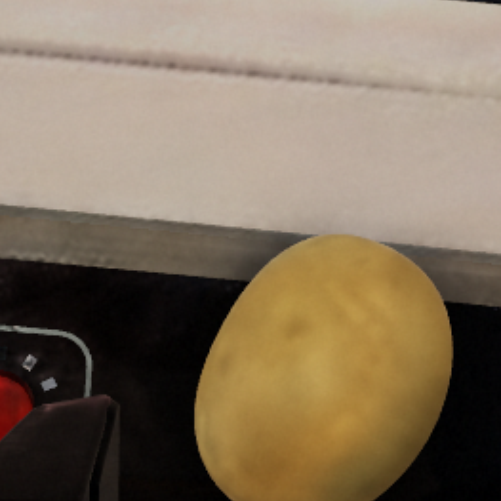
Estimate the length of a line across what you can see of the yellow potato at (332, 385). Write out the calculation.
Real size: about 3.6 cm
Edges: (220, 329), (430, 434)
Size in the image = sqrt((430 - 220)^2 + (434 - 329)^2) = 235 px
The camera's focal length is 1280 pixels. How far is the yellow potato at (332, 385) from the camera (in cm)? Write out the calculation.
Depth = focal length * real size / size in the image = 1280 * 3.6 / 235 = 19.6 cm
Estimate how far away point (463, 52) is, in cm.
21.4
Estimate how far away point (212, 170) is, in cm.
21.7
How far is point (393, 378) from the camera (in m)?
0.189
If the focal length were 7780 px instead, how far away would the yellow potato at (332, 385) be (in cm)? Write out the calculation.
Depth = focal length * real size / size in the image = 7780 * 3.6 / 235 = 119.2 cm
